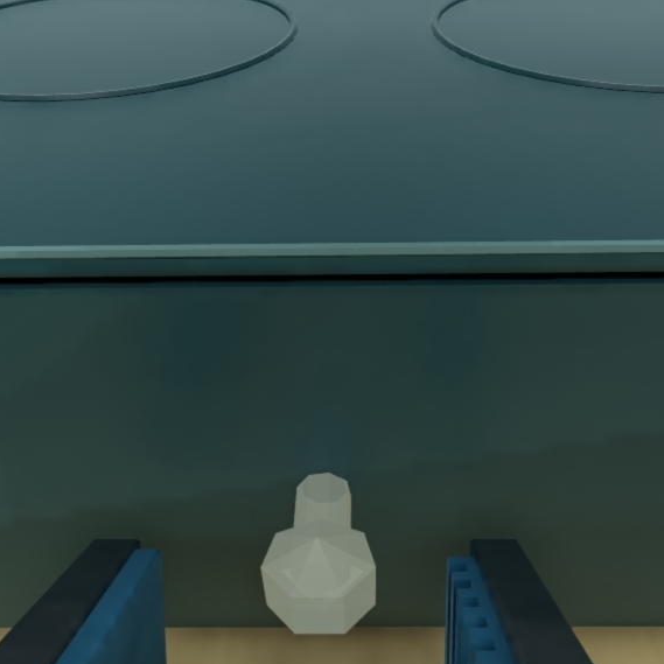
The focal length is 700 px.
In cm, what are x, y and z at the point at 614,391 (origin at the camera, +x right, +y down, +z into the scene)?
(3.6, 0.8, 8.9)

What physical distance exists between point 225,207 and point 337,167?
0.056ft

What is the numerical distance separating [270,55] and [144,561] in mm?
93

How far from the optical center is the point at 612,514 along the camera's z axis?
10.4 cm

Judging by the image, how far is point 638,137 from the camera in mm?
99

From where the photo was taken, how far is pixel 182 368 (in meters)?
0.089

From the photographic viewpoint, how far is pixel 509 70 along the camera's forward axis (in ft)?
0.401

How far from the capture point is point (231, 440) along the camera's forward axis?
9.6 centimetres

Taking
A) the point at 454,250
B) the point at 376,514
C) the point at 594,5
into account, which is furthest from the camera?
the point at 594,5

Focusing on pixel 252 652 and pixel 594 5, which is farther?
pixel 594 5

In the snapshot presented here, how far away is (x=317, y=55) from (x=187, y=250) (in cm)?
7.0

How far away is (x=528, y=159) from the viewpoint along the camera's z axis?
3.71 inches

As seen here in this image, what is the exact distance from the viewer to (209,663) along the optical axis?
12.3 centimetres

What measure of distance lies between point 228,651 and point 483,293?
8.4 cm

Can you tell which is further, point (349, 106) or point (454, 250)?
point (349, 106)

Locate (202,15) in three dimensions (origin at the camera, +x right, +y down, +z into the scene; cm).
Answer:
(-2.8, -6.9, 15.7)

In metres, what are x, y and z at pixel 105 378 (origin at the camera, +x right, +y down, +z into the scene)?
(-0.029, 0.006, 0.090)

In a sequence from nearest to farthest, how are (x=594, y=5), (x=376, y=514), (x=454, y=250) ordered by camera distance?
(x=454, y=250)
(x=376, y=514)
(x=594, y=5)

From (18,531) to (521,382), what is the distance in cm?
8.0

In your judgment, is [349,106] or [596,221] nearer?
[596,221]

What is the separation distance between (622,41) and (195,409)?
0.352 feet

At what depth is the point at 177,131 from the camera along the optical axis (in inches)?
4.14

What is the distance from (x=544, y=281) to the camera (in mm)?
80
